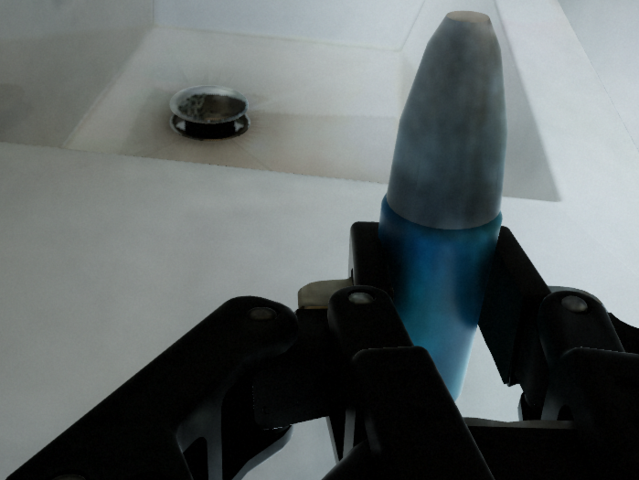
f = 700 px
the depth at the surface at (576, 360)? 10.5 cm.
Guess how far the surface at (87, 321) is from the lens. 22.9 cm.
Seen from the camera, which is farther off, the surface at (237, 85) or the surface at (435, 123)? The surface at (237, 85).
